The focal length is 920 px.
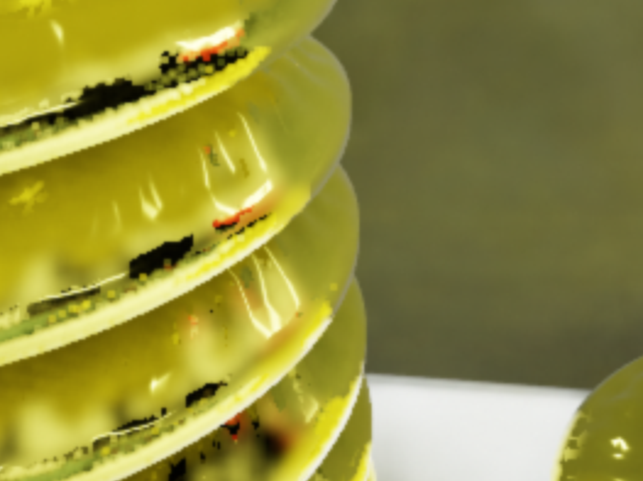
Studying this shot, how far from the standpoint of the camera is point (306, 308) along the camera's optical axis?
0.108 m

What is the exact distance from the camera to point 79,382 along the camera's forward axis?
0.093 meters

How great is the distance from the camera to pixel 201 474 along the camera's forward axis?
10.8 cm

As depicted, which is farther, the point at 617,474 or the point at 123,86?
the point at 617,474

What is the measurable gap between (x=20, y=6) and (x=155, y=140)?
0.83 inches

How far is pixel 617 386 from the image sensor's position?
6.74 inches

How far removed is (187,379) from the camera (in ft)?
0.317

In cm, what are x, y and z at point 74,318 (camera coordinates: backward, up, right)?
(-8.2, -0.7, -2.2)

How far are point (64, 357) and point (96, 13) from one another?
0.036 m

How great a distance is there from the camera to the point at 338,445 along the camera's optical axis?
138 millimetres

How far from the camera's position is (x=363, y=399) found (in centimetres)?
14.8

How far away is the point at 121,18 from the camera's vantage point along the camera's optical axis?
80 millimetres

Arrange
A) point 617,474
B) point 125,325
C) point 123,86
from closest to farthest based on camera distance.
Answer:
1. point 123,86
2. point 125,325
3. point 617,474

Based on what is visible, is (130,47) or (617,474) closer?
(130,47)

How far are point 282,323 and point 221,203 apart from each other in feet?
0.064

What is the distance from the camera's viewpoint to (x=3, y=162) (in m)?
0.072

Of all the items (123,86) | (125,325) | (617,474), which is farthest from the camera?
(617,474)

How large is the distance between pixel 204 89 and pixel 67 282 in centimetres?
2.1

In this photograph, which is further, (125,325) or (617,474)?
(617,474)

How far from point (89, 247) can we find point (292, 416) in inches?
1.66

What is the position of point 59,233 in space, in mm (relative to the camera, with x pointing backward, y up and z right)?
(-84, 1, -24)

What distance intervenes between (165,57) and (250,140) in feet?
0.069

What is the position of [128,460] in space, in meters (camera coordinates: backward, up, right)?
(-0.092, -0.022, -0.019)
